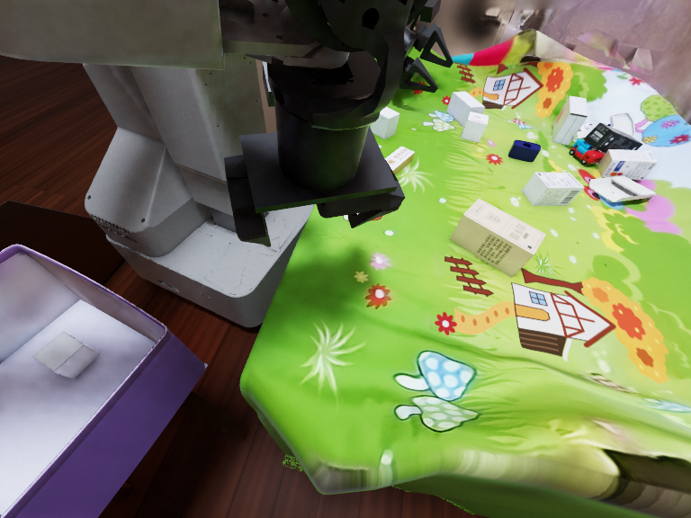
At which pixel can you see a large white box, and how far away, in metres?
(570,114), 0.566 metres

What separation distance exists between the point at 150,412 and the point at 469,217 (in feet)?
1.438

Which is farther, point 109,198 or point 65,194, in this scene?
point 65,194

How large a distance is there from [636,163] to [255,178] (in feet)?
2.236

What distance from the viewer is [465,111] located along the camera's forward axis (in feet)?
1.994

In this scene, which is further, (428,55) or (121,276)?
(121,276)

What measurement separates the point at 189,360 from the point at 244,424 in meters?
0.542

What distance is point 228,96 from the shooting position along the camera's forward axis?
56.8 cm

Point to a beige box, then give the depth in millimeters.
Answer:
(479,235), 372 millimeters

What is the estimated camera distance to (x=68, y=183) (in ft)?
4.208

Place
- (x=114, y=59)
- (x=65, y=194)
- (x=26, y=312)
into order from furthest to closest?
(x=65, y=194) → (x=26, y=312) → (x=114, y=59)

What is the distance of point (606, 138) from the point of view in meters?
0.531

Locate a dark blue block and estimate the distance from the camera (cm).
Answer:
[515,153], 55.8 cm

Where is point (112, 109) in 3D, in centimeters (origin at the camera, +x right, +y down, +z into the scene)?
(-58.3, -37.4, 70.3)

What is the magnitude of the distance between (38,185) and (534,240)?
1876mm

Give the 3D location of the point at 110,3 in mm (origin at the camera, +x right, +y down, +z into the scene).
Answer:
(-67, -73, 80)

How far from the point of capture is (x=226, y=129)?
594mm

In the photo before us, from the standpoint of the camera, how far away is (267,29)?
11.7 centimetres

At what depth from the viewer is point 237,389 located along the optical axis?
814 mm

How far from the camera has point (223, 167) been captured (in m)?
0.628
